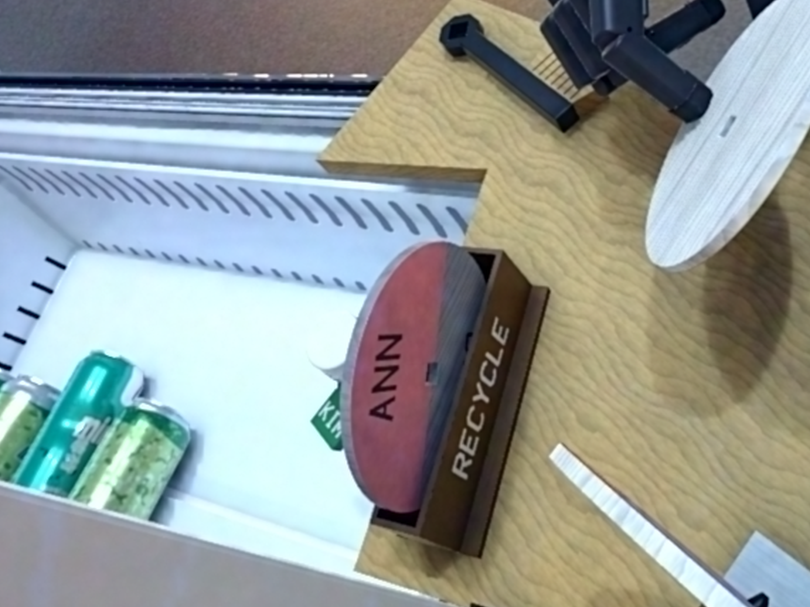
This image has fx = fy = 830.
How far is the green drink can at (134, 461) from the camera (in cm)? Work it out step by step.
Actual span: about 6.5 cm
Edge pixels: (100, 443), (168, 479)
Apparent span = sqrt((168 - 100)^2 + (479 - 443)^2) = 77 px
Depth = focal length * actual span / apparent span = 830 * 6.5 / 77 = 70.1 cm
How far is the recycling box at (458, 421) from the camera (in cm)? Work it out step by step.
Actual span: about 13.4 cm
Edge pixels: (424, 543), (506, 254)
Apparent span = sqrt((506 - 424)^2 + (543 - 254)^2) = 300 px
Depth = focal length * actual span / apparent span = 830 * 13.4 / 300 = 37.1 cm
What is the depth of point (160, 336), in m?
0.85
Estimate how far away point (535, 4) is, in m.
1.80
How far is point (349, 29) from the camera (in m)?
1.99
